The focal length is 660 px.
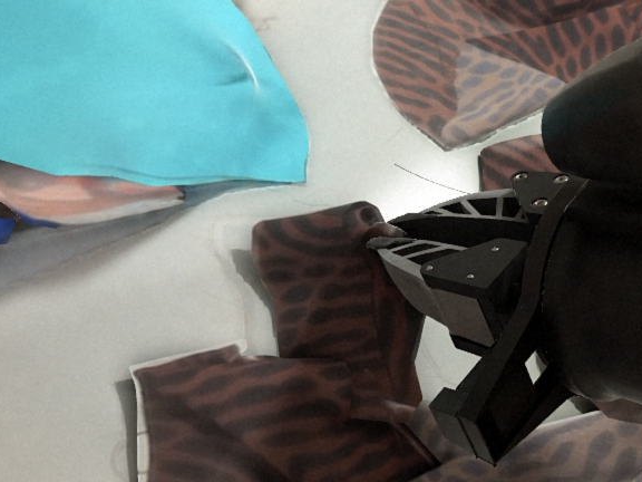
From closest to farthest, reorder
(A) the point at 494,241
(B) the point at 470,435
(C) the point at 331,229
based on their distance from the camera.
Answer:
(B) the point at 470,435 < (A) the point at 494,241 < (C) the point at 331,229

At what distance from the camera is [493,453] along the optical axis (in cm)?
20.4

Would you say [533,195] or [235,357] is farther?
[235,357]

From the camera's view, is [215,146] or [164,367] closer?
[164,367]

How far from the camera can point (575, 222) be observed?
7.86 inches

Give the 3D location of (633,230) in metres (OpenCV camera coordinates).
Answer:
(0.085, -0.003, 0.187)

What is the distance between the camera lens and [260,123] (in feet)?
1.14

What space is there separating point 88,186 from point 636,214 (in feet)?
0.72

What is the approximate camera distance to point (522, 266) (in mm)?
229

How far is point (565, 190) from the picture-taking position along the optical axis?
20.9cm

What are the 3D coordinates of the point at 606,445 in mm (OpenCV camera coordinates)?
(132, 95, 315)

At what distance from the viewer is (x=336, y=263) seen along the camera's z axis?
317mm

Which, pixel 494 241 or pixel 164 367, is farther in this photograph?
pixel 164 367

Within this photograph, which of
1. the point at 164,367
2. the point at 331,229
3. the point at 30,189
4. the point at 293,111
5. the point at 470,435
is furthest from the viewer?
the point at 293,111

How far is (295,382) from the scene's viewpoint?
301 millimetres

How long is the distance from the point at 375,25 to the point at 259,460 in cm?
26.8

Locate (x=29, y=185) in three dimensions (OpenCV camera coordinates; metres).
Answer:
(-0.125, -0.024, 0.277)

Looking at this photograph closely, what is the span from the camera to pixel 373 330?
307 mm

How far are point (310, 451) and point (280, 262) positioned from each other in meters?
0.09

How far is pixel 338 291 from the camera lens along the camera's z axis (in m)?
0.32

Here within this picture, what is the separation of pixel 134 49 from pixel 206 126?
4.8 centimetres

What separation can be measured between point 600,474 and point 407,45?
0.26 m

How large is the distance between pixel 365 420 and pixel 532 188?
0.417 feet
